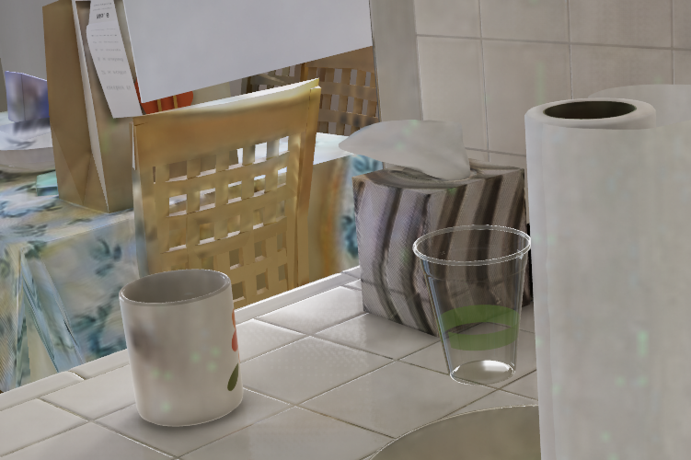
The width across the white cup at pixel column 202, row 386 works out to 3.2 in.
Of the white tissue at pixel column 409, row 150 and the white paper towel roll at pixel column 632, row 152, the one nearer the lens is the white paper towel roll.
